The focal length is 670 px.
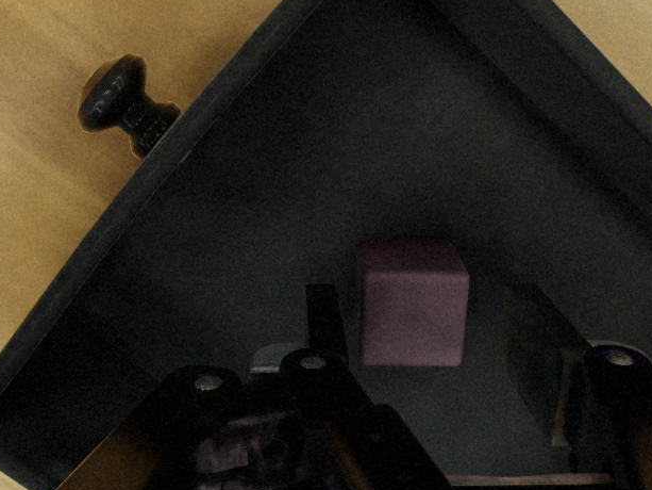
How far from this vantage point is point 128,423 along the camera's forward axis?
10.2cm

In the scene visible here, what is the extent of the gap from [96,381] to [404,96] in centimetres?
10.8

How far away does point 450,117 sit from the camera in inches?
6.83

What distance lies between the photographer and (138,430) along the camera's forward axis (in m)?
0.100

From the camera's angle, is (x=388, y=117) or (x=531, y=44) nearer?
(x=531, y=44)

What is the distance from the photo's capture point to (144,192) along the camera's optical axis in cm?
11.7

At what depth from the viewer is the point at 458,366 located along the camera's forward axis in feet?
0.644

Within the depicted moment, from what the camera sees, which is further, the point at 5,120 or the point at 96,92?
the point at 5,120

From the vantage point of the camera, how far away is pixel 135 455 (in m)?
0.094

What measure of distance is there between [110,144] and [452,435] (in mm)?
130

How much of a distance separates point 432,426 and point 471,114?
9.2cm

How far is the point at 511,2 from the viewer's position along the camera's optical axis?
11.1 cm

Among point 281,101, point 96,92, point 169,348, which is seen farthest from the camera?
point 169,348

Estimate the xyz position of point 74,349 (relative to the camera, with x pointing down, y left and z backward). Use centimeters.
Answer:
(2.8, 6.6, -17.7)

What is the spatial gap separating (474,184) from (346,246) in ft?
0.124

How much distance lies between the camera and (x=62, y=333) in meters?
0.178

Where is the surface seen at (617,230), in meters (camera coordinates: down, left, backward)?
(-0.004, -0.079, -0.185)
